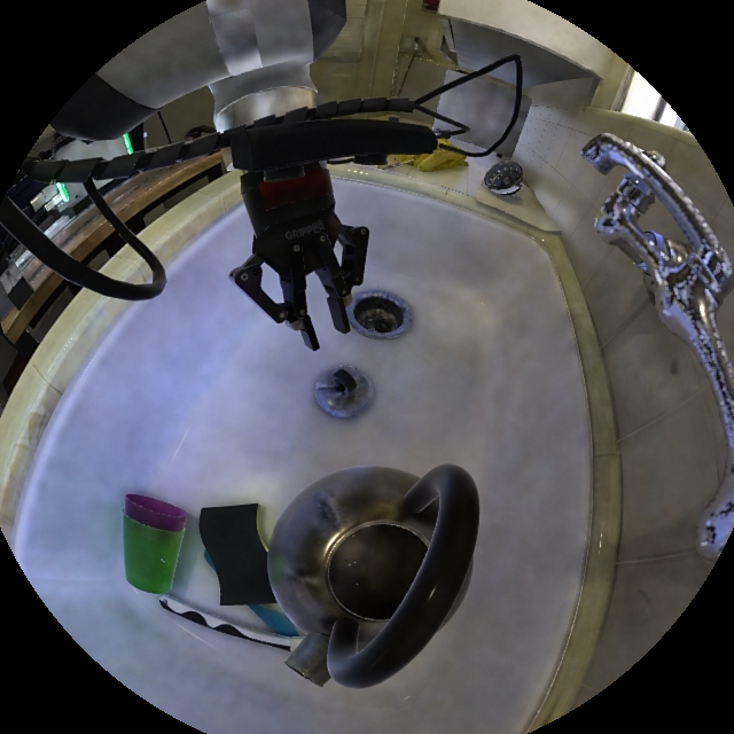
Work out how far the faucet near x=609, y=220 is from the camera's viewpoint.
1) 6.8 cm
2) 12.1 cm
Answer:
2)
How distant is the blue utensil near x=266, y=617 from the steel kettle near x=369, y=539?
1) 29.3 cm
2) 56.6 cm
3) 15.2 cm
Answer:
3)
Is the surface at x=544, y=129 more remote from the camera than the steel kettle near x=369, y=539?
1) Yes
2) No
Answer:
1)
